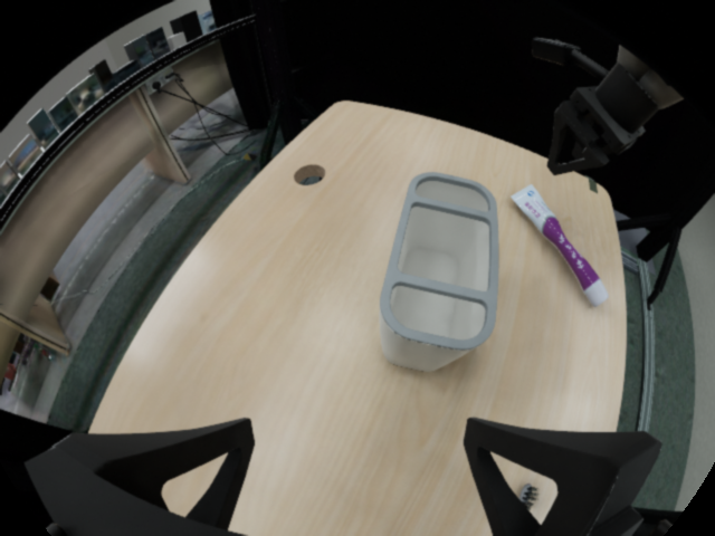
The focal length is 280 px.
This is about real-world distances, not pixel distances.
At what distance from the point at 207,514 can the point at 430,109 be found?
1.586 m

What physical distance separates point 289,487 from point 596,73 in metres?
0.489

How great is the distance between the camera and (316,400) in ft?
0.807

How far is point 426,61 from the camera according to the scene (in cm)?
112.3

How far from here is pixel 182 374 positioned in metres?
0.257

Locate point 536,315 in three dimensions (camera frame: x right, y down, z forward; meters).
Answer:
(0.208, 0.055, 0.276)

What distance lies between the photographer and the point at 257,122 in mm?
1299

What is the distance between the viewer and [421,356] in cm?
19.4

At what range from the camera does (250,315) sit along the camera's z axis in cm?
29.3

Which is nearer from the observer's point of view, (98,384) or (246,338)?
(246,338)

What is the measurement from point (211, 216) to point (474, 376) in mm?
1275

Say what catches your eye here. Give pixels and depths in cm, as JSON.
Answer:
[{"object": "toothbrush holder", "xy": [456, 310], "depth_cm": 27.2}]

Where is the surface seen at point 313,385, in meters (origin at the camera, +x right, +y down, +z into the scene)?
(-0.043, 0.114, 0.253)

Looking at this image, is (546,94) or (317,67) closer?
(546,94)

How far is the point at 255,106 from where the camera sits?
1.229m

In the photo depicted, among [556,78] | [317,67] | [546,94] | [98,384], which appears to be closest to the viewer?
[98,384]

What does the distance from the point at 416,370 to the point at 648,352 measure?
4.326ft

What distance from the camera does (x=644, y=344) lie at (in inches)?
28.93
